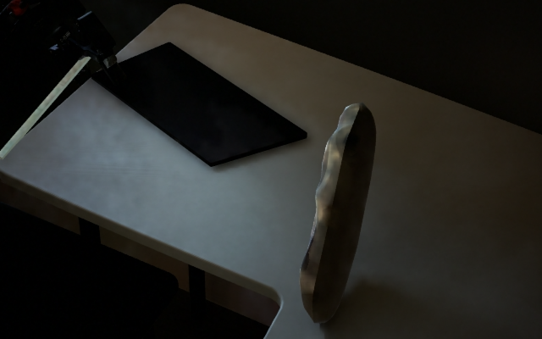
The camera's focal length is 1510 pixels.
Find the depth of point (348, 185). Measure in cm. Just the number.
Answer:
176
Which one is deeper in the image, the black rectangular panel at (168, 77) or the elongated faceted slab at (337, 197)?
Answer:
black rectangular panel
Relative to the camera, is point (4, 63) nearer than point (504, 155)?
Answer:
nope
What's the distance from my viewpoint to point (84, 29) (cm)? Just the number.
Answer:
208
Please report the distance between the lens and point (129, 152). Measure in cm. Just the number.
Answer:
202
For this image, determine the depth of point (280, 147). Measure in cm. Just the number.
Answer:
203
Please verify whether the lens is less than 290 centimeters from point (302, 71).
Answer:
yep
